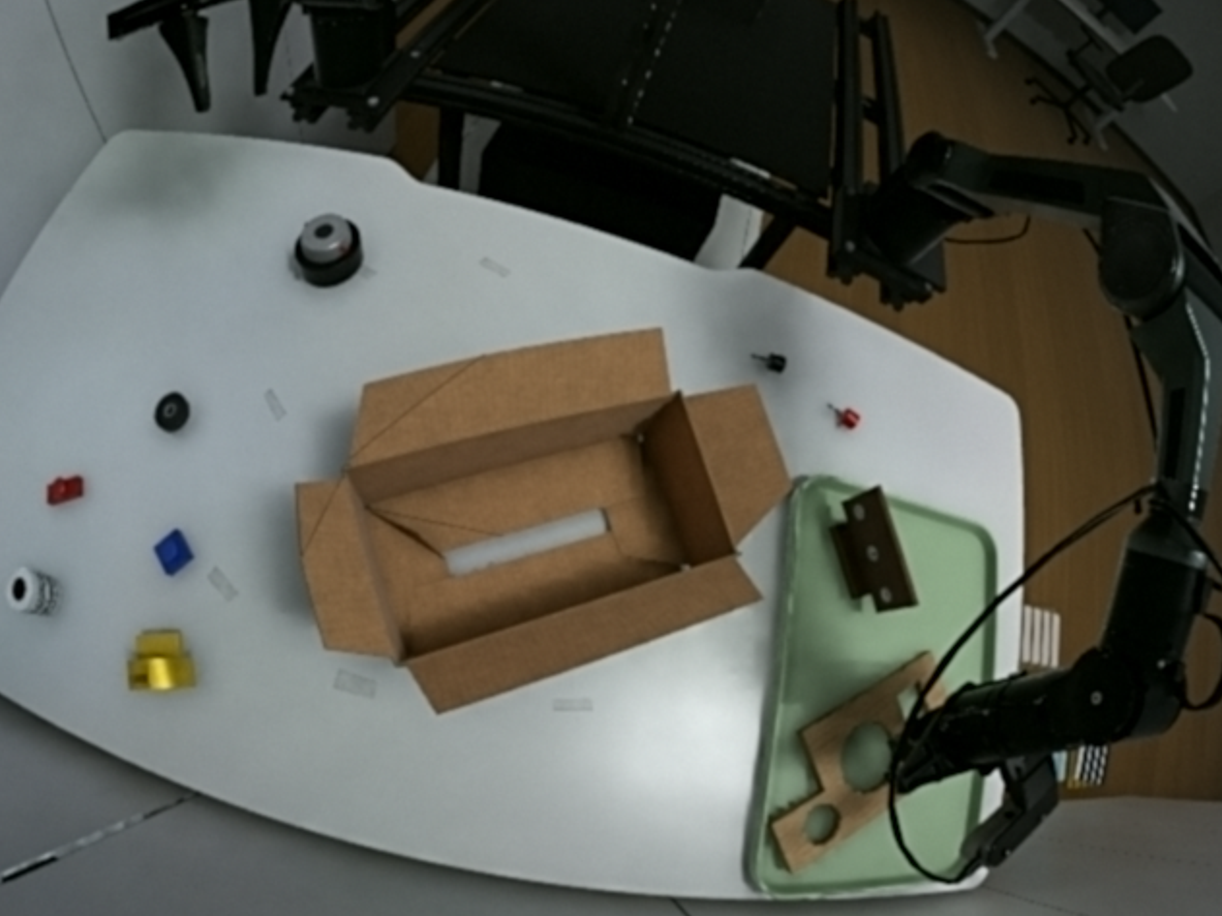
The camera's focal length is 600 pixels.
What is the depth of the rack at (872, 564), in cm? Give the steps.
True size ~ 10.6 cm
Edge pixels: (851, 497), (889, 611)
Size in the image = sqrt((889 - 851)**2 + (611 - 497)**2) = 120 px
Depth = focal length * true size / size in the image = 600 * 10.6 / 120 = 53.0 cm
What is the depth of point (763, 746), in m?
0.482
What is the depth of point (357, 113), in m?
0.434
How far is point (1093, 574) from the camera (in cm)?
180.5
